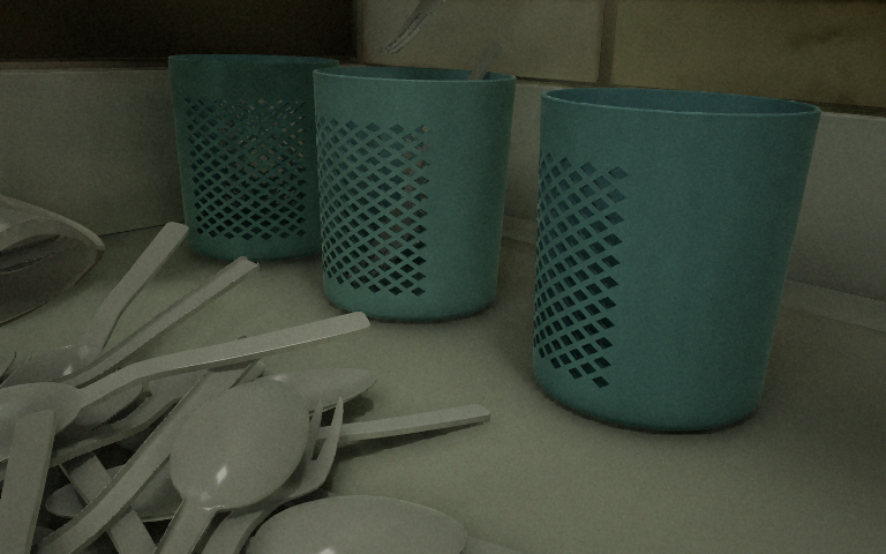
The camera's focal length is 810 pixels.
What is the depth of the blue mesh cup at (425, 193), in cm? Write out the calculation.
Physical size ≈ 8.3 cm
Edges: (319, 193), (505, 193)
Size in pixels = 505 - 319 = 186 px
Depth = focal length × physical size / size in pixels = 810 × 8.3 / 186 = 36.1 cm
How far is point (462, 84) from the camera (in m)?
0.331
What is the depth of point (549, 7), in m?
0.488
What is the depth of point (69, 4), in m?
0.457
